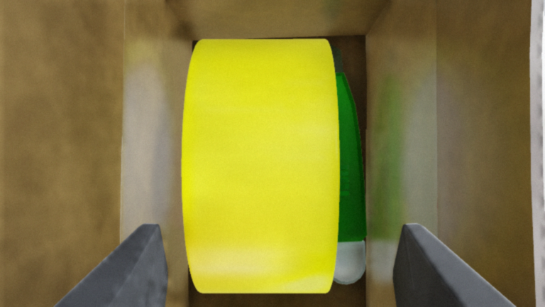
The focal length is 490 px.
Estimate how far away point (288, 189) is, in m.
0.14
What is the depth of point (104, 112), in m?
0.12
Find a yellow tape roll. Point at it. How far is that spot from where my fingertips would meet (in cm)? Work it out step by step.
Where the fingertips would meet: at (280, 247), depth ≈ 9.0 cm
Yellow tape roll: at (287, 208), depth ≈ 14.3 cm
Forward = object depth - fingertip depth = 14.3 - 9.0 = 5.3 cm
Right of the fingertips ≈ 0.3 cm
Down from the fingertips ≈ -0.1 cm
Total distance = √(forward² + right² + down²) = √(5.3² + 0.3² + (-0.1)²) = 5.3 cm
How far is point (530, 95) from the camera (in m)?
0.09
